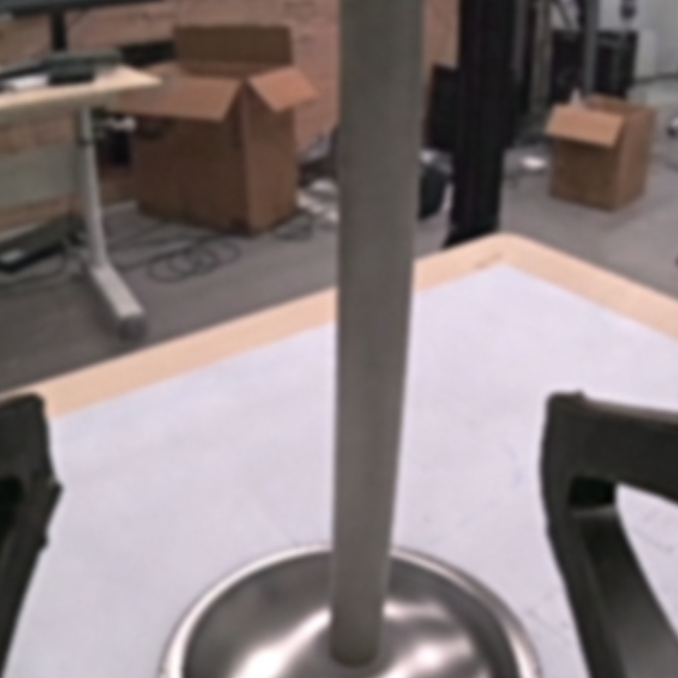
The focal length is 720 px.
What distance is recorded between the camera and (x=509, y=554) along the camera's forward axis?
323 millimetres

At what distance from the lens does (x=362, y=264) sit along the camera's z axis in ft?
0.55

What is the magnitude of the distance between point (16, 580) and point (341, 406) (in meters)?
0.12

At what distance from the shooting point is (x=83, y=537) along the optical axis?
1.073ft

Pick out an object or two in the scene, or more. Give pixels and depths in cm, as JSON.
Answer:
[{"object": "utensil stand", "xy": [345, 591], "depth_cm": 22.6}]

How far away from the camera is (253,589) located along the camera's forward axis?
29.2 cm

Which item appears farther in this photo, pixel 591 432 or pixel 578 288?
pixel 578 288

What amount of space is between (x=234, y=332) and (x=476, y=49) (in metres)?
0.98

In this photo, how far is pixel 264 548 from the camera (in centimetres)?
32.8

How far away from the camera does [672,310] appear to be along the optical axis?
57.9 cm

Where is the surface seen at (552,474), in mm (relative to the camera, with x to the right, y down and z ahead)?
(29, 19, 94)

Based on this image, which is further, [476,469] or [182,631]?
[476,469]

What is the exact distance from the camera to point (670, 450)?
0.06 meters

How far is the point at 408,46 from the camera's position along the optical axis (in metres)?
0.14

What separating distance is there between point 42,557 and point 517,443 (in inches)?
10.13

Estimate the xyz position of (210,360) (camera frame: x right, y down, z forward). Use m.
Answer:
(-0.092, 0.016, 0.511)

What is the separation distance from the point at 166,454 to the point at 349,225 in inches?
10.15
